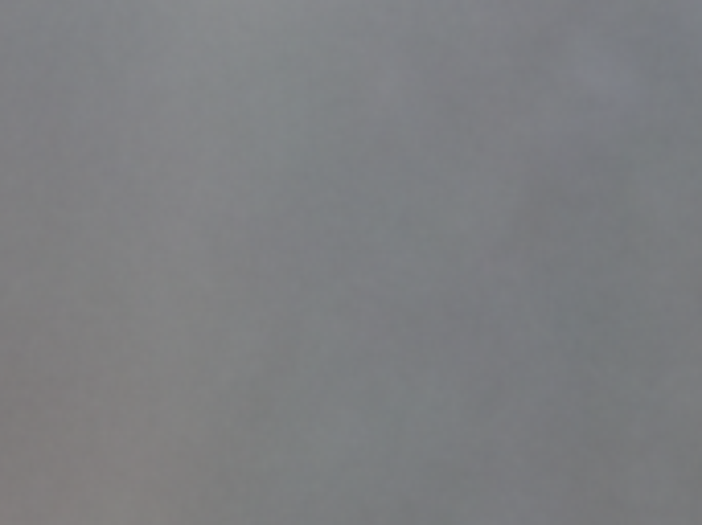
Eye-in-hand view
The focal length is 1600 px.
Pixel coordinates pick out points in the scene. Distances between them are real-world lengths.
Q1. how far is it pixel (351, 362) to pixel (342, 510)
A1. 2.5 cm

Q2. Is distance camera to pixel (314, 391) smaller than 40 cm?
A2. yes

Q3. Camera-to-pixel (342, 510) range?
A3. 26.3 cm

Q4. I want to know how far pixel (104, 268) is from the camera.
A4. 29.1 cm

